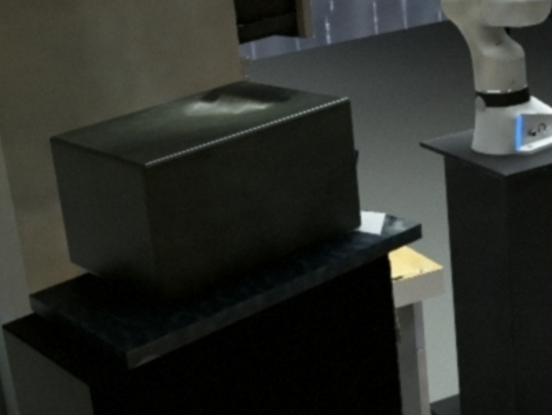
Input: Quick sanity check: the surface at column 0, row 303 more than 360 cm out from the camera? Return JSON.
Output: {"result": false}
Input: Give the range difference of the surface at column 393, row 341 relative to the surface at column 157, row 254. In centimetres, please. A rough figure will do. Return JSON.
Output: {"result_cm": 21}
Input: Give an estimate of the distance between the surface at column 393, row 341 and the surface at column 486, row 198. In centimetres, please. A rough figure will do. Return JSON.
Output: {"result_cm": 116}
Input: Of the surface at column 138, row 267 and the surface at column 486, row 198, which one is farther from the camera? Return JSON.
Output: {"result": "surface at column 486, row 198"}
Input: Looking at this photo, what's the depth of the surface at column 258, row 202? In centimetres, please. A rough figure will do. Return JSON.
Output: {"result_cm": 115}
Input: What depth would a depth sensor at the camera report for the surface at column 223, row 162? In centimetres, please. A rough figure will do. Return JSON.
Output: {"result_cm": 111}
